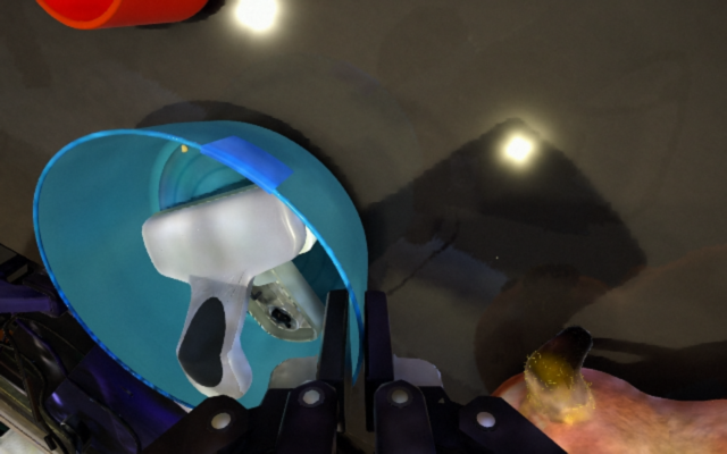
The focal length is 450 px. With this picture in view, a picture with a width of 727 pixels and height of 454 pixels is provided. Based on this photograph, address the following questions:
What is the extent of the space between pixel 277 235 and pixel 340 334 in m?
0.038

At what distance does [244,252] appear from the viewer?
0.151 m

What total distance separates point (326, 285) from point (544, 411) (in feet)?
0.307

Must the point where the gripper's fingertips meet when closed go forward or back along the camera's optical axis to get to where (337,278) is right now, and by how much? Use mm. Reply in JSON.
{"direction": "forward", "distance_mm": 38}

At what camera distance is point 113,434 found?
49.3cm

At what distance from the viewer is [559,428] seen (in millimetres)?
151

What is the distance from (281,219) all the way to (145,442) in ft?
1.519

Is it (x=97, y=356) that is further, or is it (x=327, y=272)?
(x=97, y=356)

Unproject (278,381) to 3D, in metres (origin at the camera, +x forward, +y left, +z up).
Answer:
(0.112, 0.021, -0.039)

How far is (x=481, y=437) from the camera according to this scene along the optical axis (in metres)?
0.092

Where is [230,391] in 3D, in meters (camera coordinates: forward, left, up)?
(0.150, 0.045, -0.055)

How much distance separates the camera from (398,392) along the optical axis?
0.102m

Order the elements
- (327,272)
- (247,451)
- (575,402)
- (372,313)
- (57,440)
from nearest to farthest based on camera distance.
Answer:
(247,451), (372,313), (575,402), (327,272), (57,440)

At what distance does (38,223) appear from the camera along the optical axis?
0.498ft

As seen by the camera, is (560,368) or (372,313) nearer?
(372,313)

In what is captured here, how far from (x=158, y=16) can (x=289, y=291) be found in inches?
3.89

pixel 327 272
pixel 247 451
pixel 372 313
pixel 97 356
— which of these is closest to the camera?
pixel 247 451

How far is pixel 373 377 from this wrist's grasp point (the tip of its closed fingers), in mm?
38

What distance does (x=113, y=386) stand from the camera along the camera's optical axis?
17.45 inches

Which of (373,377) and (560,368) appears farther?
(560,368)

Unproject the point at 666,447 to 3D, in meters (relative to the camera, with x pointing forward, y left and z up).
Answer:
(0.146, -0.099, -0.072)

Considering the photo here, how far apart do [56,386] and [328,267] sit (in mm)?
510

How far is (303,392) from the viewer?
10.2 cm

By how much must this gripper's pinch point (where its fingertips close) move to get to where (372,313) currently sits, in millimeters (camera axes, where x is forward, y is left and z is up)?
(-16, -5, 4)

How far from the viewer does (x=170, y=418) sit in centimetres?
44.1

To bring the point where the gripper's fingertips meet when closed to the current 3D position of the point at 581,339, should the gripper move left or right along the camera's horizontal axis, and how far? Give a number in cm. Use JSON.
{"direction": "right", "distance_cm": 7.7}

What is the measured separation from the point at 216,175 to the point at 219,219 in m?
0.030
